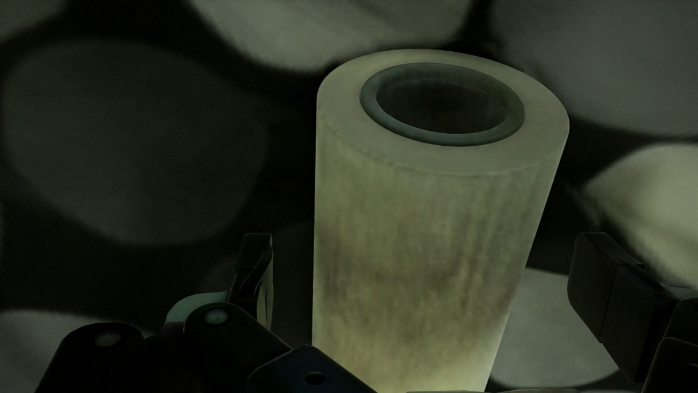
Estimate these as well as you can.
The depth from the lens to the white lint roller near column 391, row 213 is 5.2 in.
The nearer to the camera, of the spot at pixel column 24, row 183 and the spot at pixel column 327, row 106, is the spot at pixel column 327, row 106.
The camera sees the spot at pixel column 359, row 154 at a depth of 5.0 in.
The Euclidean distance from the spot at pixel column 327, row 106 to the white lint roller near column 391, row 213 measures 1.2 in.
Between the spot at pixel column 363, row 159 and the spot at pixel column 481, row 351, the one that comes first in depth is the spot at pixel column 363, row 159.
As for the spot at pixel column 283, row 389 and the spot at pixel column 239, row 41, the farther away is the spot at pixel column 239, row 41.
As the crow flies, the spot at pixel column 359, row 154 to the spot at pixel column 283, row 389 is 2.2 in.
